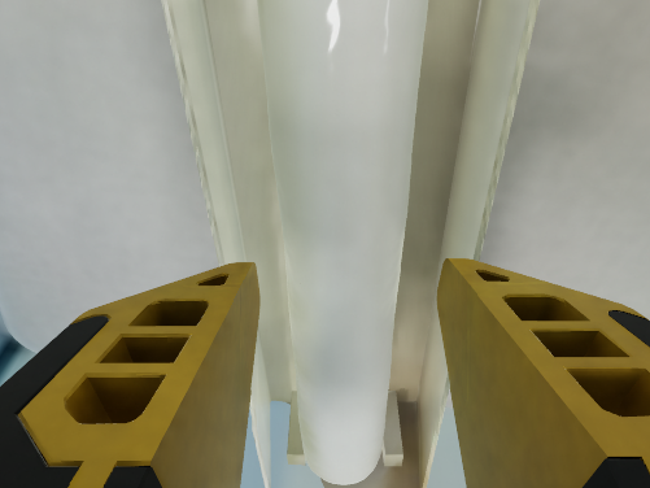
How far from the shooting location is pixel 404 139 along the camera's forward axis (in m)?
0.13

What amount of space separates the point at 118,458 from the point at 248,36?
0.454 feet

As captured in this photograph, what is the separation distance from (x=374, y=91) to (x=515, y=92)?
0.03 m

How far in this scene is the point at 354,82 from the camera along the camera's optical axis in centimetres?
11.2

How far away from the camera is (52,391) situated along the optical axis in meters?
0.06

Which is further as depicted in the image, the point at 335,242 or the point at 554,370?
the point at 335,242

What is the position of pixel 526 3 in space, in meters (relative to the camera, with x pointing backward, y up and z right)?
(-0.102, 0.051, 0.043)

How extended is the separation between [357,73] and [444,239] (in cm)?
11.2

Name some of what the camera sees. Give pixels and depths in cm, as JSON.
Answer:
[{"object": "plastic wrap roll", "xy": [345, 118], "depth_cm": 11.8}]

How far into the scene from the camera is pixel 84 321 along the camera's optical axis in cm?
8.1

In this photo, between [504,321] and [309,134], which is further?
[309,134]

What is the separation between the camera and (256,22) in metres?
0.15

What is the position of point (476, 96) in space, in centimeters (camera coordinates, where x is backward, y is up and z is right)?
(-15.2, 4.6, 4.8)

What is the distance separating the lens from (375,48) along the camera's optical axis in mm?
108

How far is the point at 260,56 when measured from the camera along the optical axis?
0.527 ft

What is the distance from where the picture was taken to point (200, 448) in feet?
0.23

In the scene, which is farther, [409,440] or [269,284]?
[409,440]

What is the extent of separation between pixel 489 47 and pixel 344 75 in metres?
0.05
